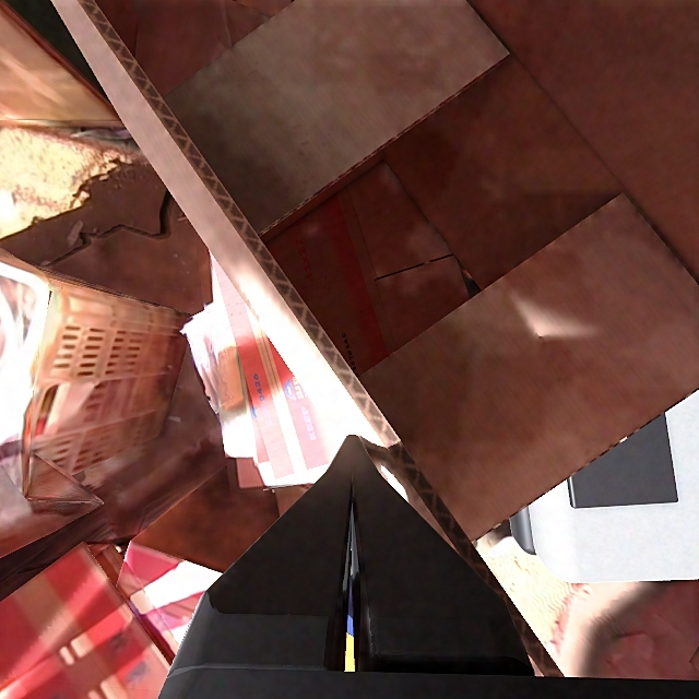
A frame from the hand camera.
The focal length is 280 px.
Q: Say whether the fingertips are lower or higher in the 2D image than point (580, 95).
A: Lower
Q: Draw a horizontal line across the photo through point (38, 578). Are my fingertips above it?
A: Yes
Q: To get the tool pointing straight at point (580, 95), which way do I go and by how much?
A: 149 mm to the right, 163 mm up
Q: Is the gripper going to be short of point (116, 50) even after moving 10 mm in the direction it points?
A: Yes
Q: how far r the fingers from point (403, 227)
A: 445 mm
